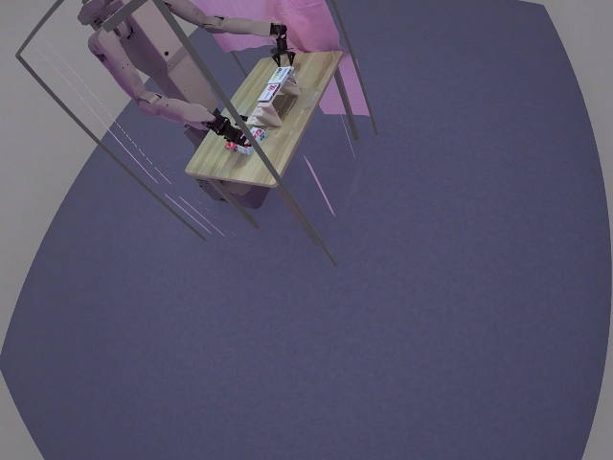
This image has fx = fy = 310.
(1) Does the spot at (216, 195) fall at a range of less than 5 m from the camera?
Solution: yep
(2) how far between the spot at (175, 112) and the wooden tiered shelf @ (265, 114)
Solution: 0.43 m
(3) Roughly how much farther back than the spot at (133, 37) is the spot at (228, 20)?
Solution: 0.33 m
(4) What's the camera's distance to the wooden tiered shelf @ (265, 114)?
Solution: 1.42 m
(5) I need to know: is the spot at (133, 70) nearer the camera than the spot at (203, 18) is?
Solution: yep
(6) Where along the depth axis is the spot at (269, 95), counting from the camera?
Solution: 1.33 m
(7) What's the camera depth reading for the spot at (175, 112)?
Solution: 1.24 m
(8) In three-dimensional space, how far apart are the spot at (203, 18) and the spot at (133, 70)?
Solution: 0.60 m
